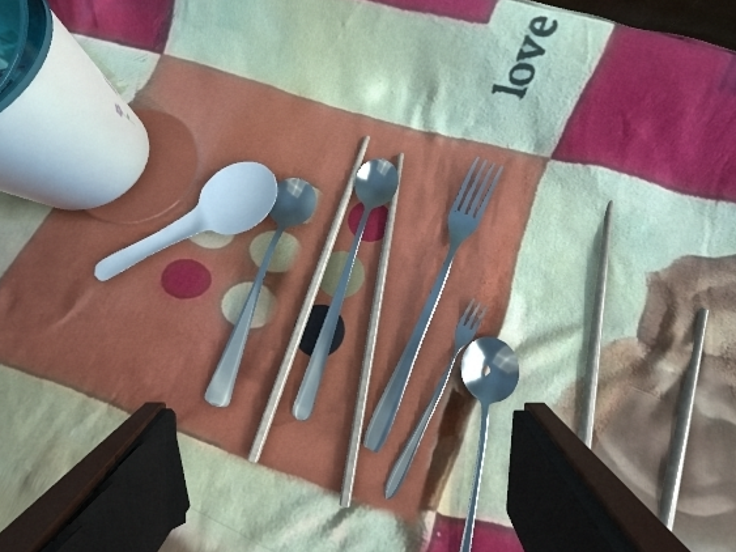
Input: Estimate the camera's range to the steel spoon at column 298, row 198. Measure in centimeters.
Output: Roughly 26 centimetres.
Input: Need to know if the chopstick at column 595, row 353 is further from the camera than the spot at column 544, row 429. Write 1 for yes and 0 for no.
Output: 1
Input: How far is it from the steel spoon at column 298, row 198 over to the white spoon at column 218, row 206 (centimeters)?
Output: Roughly 6 centimetres.
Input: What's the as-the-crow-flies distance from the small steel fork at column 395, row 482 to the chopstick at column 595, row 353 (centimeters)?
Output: Roughly 16 centimetres.
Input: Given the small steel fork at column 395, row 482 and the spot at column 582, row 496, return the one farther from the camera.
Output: The small steel fork at column 395, row 482.
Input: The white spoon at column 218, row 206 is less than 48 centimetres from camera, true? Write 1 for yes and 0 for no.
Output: 1
